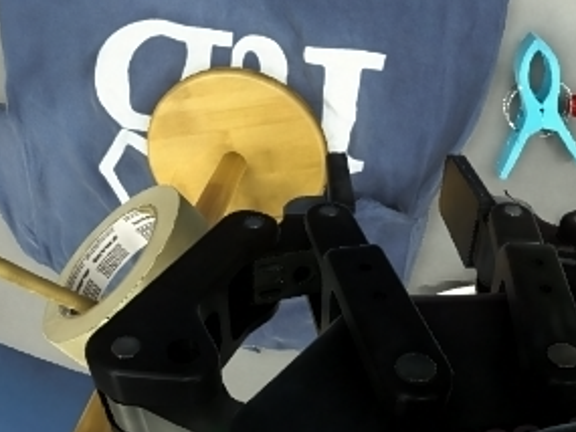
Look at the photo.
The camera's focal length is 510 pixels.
In camera coordinates, the blue clip at (x=536, y=112) has a depth of 36.5 centimetres.
Out of the spot at (x=318, y=225) and the spot at (x=534, y=126), closest to the camera is the spot at (x=318, y=225).
Looking through the camera, the spot at (x=332, y=214) is about 12.4 centimetres away.
For the spot at (x=308, y=396) versus the spot at (x=29, y=219), the deeper object is the spot at (x=29, y=219).
